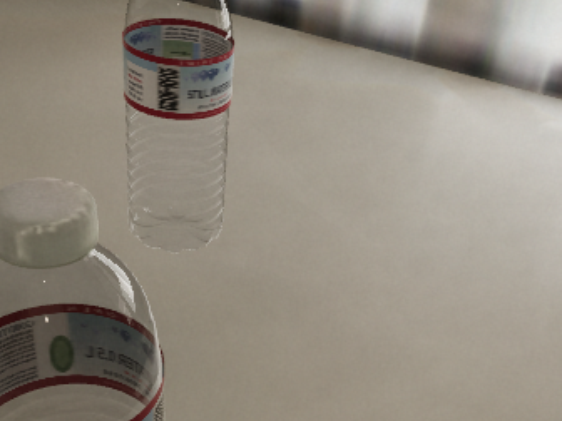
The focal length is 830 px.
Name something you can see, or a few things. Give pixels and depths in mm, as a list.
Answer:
- clear water bottle (189, 167): 516 mm

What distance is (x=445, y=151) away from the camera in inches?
28.27

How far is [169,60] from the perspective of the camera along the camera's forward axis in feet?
1.565

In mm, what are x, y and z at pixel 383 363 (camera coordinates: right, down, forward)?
(60, 89, 477)

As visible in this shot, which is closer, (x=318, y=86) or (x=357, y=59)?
(x=318, y=86)

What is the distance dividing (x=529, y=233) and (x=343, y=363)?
0.719ft

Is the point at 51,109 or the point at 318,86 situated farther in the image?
the point at 318,86

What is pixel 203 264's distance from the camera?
0.545 metres

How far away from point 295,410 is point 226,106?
0.189 m

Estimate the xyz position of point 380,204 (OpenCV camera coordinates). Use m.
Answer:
(0.076, -0.004, 0.630)

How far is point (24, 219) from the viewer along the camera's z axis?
222mm

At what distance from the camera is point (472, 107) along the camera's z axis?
0.803m

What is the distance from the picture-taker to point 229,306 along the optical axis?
0.510 metres

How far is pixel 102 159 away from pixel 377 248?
22.3 centimetres

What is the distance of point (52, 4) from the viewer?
918 mm

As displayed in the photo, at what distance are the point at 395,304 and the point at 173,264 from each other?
145 mm

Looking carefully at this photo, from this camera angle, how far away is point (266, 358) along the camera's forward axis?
47.3 centimetres

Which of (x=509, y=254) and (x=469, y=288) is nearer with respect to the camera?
(x=469, y=288)
